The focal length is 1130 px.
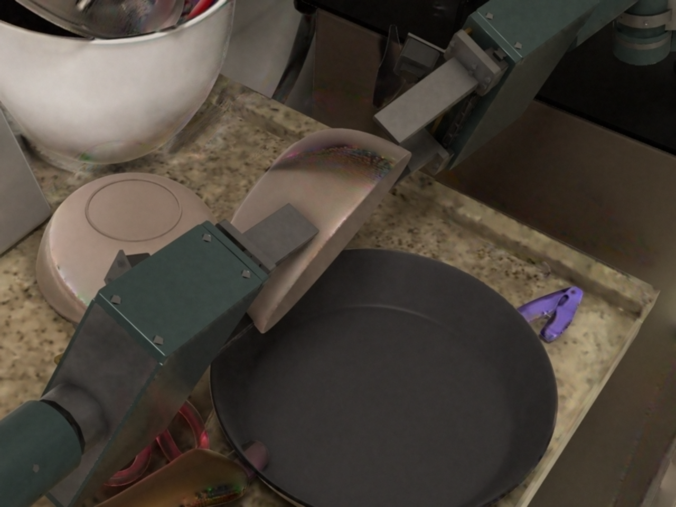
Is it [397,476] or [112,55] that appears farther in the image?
[112,55]

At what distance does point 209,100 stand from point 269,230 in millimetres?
431

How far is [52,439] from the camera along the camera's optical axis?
20.04 inches

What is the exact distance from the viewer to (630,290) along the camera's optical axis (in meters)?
0.88

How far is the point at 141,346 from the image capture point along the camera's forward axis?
50.1cm

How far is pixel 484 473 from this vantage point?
76.1 cm

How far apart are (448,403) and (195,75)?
313 mm

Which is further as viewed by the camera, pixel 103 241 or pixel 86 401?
pixel 103 241

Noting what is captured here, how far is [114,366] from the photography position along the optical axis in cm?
51.7

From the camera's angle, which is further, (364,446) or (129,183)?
(129,183)

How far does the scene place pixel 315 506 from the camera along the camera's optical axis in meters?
0.69

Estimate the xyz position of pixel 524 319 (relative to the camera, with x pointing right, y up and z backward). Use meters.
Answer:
(0.134, -0.048, -0.809)

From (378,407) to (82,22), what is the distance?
0.34 m

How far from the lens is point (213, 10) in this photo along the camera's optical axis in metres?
0.83

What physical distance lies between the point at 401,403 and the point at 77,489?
284 millimetres

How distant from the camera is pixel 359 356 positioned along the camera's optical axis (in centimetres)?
82.3

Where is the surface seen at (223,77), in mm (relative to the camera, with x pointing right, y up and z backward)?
(-104, 160, -1024)

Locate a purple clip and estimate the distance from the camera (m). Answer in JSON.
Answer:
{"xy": [561, 316], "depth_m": 0.862}
